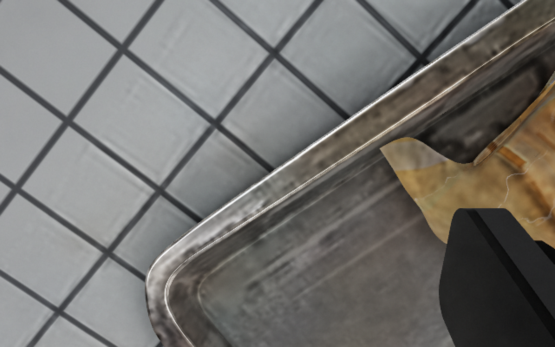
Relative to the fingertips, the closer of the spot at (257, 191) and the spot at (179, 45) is the spot at (257, 191).
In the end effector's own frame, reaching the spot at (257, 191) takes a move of 0.006 m to the right, 0.043 m down and 0.094 m forward.
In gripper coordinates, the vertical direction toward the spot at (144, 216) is down.
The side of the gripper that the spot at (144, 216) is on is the left.
